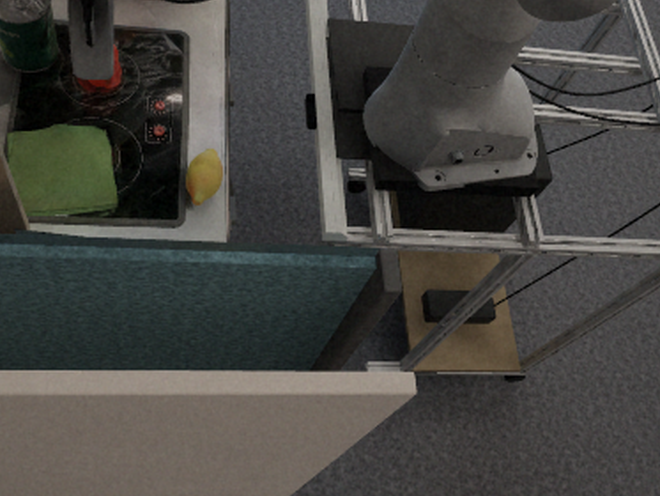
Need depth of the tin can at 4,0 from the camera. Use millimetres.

735 millimetres

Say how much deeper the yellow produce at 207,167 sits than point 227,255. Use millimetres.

135 millimetres

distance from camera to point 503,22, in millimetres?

660 millimetres

